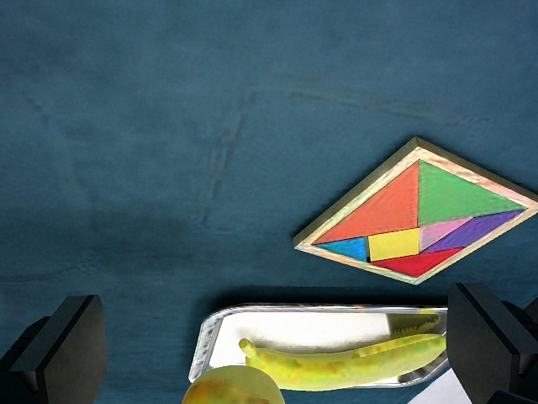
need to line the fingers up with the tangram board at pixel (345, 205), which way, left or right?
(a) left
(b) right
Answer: b
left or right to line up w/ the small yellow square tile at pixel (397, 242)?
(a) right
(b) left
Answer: a
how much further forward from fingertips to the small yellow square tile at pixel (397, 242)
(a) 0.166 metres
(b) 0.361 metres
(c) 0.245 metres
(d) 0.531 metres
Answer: c
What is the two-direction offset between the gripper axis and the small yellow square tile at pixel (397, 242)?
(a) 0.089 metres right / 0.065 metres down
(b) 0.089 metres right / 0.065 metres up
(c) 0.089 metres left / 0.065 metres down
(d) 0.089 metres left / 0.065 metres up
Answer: a
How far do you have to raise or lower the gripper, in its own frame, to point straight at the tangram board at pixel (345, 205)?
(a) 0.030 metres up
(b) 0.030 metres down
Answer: b
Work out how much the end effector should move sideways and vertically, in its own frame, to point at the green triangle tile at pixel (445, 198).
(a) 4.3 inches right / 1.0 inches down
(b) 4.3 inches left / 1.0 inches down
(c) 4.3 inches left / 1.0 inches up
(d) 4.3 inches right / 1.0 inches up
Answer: a
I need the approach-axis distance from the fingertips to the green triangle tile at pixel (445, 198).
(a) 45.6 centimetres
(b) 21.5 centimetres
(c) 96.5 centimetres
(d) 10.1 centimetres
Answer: b
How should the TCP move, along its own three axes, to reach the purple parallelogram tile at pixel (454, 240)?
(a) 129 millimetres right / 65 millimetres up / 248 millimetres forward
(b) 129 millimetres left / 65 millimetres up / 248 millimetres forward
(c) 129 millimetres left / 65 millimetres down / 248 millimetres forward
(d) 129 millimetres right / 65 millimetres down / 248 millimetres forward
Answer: d
